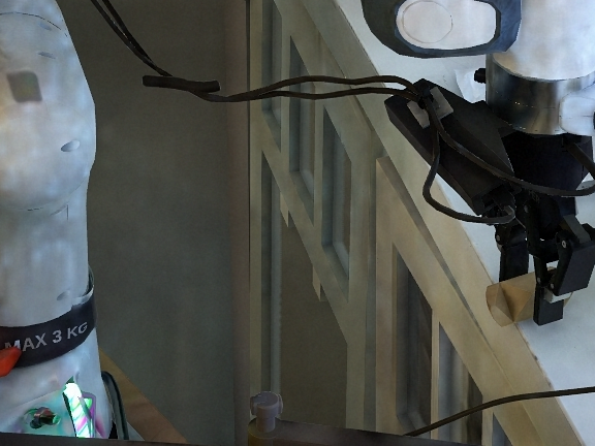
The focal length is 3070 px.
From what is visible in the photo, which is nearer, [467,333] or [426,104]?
[426,104]

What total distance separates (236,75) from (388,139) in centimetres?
68.4

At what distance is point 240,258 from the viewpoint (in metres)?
3.386

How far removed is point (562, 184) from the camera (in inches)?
86.96

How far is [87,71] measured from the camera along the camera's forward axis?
3.254 m

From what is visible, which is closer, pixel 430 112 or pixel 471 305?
pixel 430 112

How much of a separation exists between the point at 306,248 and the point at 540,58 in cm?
91.5

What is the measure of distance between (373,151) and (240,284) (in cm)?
72.2

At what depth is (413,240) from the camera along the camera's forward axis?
260.4cm

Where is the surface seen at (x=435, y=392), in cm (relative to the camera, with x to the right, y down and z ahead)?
(11.8, 14.5, 262.5)

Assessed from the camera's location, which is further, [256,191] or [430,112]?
[256,191]

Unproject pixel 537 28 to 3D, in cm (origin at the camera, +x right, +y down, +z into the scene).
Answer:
(16.7, -13.5, 212.6)

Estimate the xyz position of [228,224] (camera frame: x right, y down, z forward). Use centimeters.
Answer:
(-7.6, 0.2, 341.5)

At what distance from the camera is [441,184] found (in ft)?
8.063

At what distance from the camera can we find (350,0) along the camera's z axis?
105.76 inches

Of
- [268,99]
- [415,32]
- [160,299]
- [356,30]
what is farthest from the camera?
[160,299]

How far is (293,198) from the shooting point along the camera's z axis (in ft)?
10.035

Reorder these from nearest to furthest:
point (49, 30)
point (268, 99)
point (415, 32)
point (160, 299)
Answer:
1. point (415, 32)
2. point (49, 30)
3. point (268, 99)
4. point (160, 299)

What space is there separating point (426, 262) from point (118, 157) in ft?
2.659

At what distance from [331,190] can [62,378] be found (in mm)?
603

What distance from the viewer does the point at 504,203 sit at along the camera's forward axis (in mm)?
2119

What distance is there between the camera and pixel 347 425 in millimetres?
2954

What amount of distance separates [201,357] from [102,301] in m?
0.151
